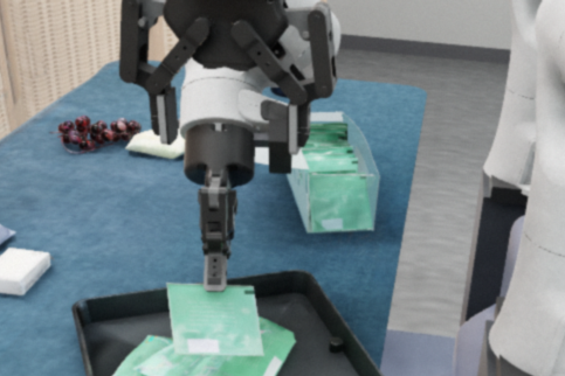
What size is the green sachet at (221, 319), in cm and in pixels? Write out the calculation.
Physical size ≈ 8.8 cm
Edge pixels: (170, 318), (258, 320)
Size in pixels = √((258 - 170)² + (320 - 318)²) = 88 px
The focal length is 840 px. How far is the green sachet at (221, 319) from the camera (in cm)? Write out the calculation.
Distance = focal length · physical size / size in pixels = 840 · 8.8 / 88 = 84.0 cm
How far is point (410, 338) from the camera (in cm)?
155.1
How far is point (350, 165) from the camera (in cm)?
125.7
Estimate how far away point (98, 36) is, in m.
2.239
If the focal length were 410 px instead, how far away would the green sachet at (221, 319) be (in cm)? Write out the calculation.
Distance = focal length · physical size / size in pixels = 410 · 8.8 / 88 = 41.0 cm
